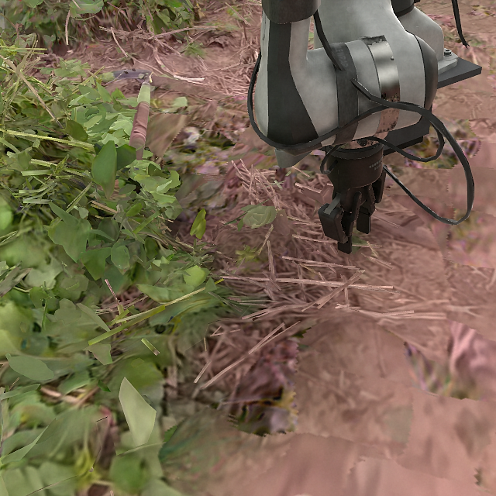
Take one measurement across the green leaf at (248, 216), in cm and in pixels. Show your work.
Physical size ≈ 3.7 cm
Edge pixels: (245, 206), (253, 228)
Size in pixels = √((253 - 245)² + (228 - 206)²) = 23 px
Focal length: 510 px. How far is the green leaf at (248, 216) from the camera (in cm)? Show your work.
Depth = focal length · physical size / size in pixels = 510 · 3.7 / 23 = 82.0 cm
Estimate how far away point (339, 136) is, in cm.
50.3
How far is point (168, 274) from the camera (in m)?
0.746
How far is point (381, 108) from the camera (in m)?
0.469
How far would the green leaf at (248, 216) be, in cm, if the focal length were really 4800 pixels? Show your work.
Depth = focal length · physical size / size in pixels = 4800 · 3.7 / 23 = 772.2 cm
